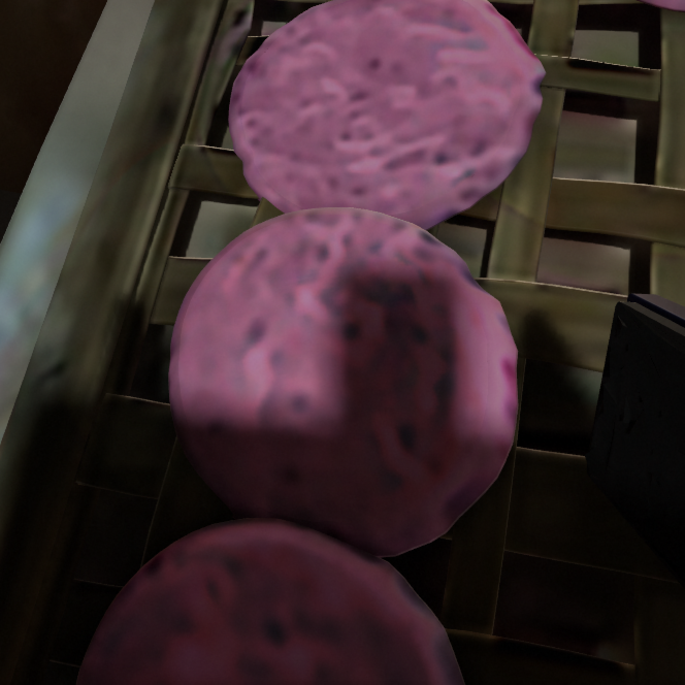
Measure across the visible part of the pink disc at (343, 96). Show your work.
True size ≈ 8.2 cm
Edge pixels: (233, 83), (535, 121)
Size in the image = sqrt((535 - 233)^2 + (121 - 83)^2) = 304 px
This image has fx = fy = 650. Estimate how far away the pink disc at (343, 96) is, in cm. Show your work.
Depth = focal length * true size / size in the image = 650 * 8.2 / 304 = 17.5 cm
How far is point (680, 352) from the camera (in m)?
0.070
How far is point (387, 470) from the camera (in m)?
0.139
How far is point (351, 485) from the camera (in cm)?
14.0
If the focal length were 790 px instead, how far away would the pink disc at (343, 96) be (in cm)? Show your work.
Depth = focal length * true size / size in the image = 790 * 8.2 / 304 = 21.3 cm
